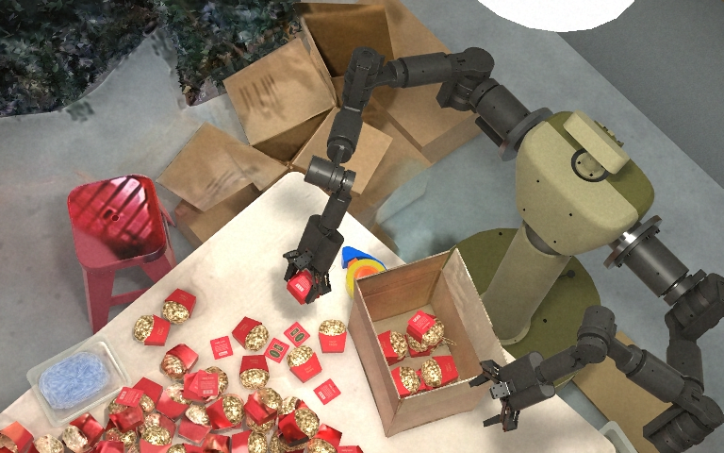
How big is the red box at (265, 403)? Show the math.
Physical span ~ 8.8 cm
Endpoints: (250, 418), (277, 392)
Span in the image = sqrt((277 - 250)**2 + (418 - 392)**2) = 37 px
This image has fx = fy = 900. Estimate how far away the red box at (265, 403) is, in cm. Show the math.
Distance = focal length * physical span / span in the image = 900 * 8.8 / 37 = 214.1 cm
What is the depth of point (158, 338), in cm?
231.6
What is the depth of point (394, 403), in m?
2.050
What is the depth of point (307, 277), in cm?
214.6
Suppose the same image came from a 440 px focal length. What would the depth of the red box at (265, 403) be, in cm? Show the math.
Distance = focal length * physical span / span in the image = 440 * 8.8 / 37 = 104.6 cm
